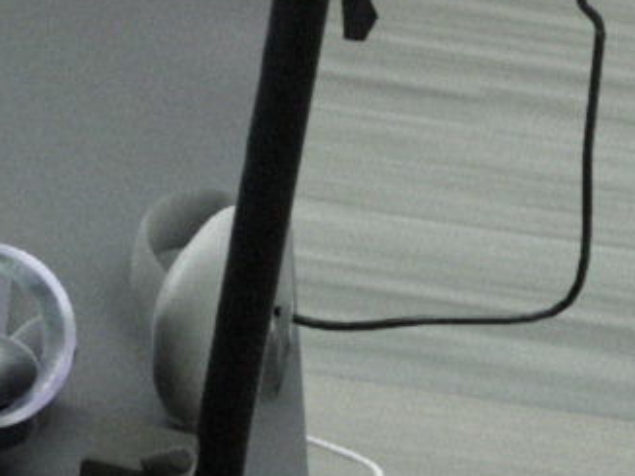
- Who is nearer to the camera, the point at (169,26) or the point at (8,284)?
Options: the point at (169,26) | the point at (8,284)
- the point at (8,284)
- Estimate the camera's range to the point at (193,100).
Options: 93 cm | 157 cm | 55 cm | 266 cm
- 266 cm
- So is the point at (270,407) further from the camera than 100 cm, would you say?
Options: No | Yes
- Yes
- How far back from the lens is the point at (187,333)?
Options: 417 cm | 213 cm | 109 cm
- 213 cm
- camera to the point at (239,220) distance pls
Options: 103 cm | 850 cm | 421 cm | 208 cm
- 208 cm
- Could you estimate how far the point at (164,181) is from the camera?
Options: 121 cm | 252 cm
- 252 cm
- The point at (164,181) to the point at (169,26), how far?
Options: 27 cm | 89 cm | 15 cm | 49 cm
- 27 cm
